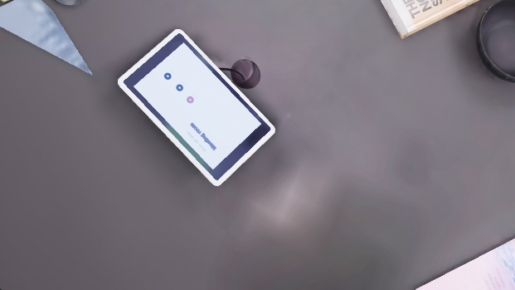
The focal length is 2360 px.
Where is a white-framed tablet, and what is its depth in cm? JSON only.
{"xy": [198, 116], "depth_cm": 436.0}
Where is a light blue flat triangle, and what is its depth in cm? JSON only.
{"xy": [41, 30], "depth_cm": 435.8}
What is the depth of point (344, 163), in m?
4.476
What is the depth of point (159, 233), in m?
4.302
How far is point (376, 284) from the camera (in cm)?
441.2
